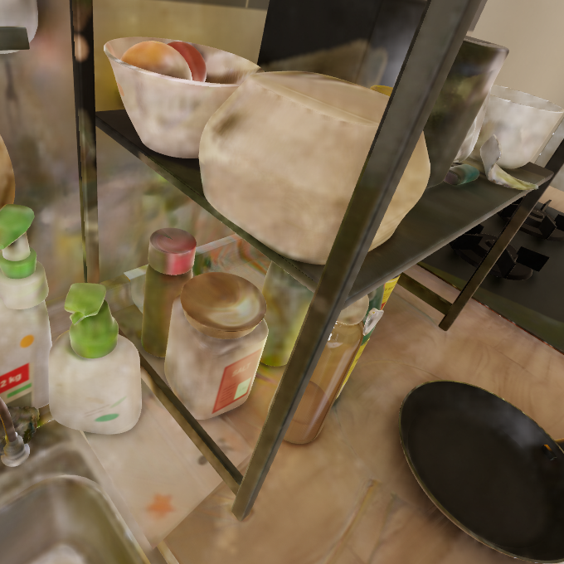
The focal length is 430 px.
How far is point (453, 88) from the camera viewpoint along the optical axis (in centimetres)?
37.8

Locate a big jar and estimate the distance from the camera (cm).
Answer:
(224, 363), 45.5 cm

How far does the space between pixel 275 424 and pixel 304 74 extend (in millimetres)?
274

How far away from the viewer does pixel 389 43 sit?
40.5cm

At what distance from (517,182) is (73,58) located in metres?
0.482

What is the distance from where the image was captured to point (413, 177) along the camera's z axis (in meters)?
0.298

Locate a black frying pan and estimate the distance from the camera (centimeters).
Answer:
(488,441), 60.5 centimeters

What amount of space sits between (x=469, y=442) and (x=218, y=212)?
480mm

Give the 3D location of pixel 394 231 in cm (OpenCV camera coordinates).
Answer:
(8.9, -4.2, 35.5)

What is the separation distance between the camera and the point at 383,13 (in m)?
0.373

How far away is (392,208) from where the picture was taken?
0.936 ft

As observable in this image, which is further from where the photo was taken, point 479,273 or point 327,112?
point 479,273

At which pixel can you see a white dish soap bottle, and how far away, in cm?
(104, 394), 42.5 cm

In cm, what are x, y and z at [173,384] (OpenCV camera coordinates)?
(-13.5, 12.5, 51.9)

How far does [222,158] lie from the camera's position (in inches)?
11.22

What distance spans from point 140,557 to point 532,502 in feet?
1.491

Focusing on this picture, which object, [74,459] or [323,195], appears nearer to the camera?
[323,195]

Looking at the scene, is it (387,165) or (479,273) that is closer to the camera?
(387,165)

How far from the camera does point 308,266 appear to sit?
286mm

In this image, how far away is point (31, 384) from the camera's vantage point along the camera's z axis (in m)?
0.436
